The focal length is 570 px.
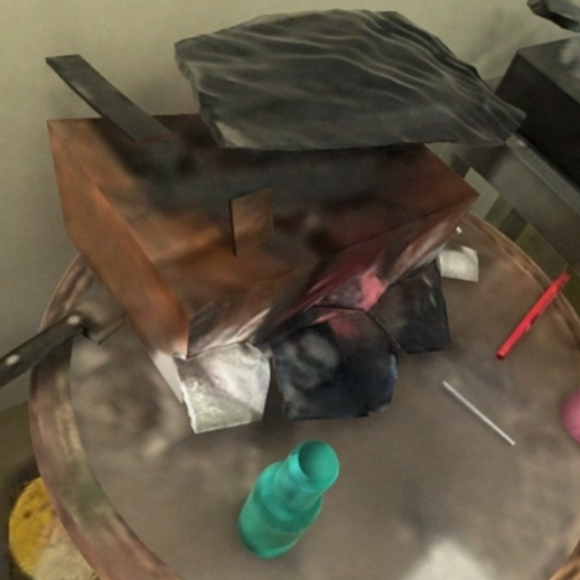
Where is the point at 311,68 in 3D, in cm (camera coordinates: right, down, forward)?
(1.3, -13.7, 37.2)

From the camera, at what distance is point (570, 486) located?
0.47 metres

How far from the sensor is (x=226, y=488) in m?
0.40

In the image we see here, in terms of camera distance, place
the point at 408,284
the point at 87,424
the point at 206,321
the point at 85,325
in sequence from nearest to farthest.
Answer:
the point at 206,321
the point at 87,424
the point at 85,325
the point at 408,284

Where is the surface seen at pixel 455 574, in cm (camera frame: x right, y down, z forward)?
(12.0, 20.6, 40.0)

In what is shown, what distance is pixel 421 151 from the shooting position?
49.4 centimetres

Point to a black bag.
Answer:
(438, 96)

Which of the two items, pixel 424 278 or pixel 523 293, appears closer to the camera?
pixel 424 278

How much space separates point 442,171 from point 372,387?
7.34 inches

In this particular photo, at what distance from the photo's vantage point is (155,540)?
37.1 centimetres

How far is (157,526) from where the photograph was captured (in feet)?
1.24

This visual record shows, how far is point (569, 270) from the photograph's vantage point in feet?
3.94

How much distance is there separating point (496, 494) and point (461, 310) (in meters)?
0.18

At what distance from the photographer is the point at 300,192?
433 millimetres

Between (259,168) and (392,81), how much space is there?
0.382 ft

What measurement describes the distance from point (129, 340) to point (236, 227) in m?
0.16

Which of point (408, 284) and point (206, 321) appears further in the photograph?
point (408, 284)

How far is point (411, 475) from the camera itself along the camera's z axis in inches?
17.40
